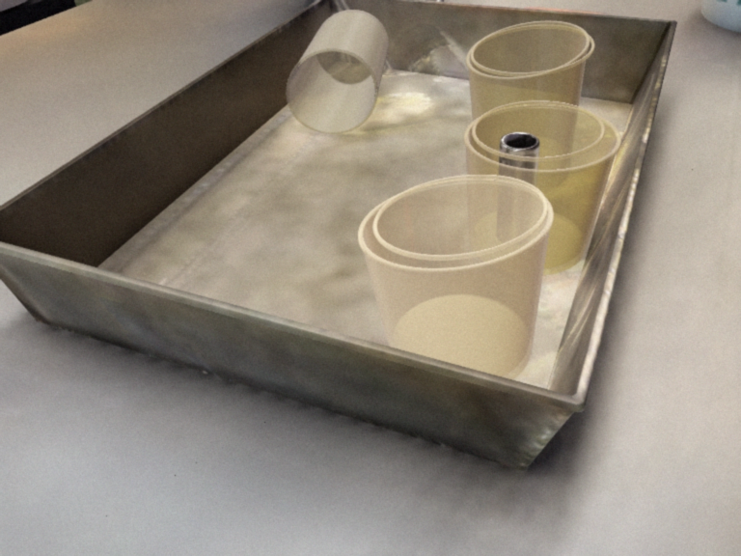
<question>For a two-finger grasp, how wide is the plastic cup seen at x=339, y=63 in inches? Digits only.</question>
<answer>2</answer>
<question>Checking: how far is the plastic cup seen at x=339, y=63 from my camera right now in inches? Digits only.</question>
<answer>20</answer>
